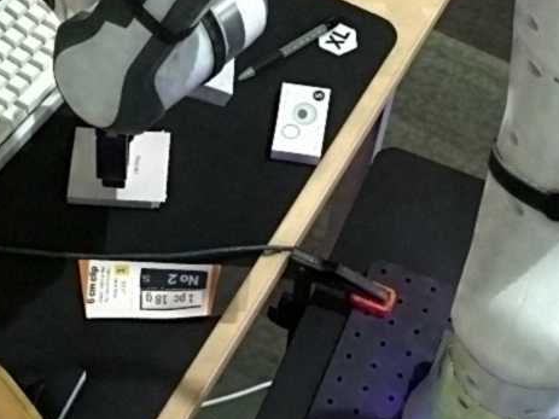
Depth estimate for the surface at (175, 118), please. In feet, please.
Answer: 4.9 ft
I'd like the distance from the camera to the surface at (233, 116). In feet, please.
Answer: 4.9 ft
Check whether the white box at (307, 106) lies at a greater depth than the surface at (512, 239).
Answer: yes
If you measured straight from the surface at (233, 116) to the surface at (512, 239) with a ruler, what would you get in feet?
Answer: 2.0 ft
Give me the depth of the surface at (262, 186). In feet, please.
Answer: 4.8 ft
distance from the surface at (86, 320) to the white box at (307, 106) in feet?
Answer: 1.1 ft
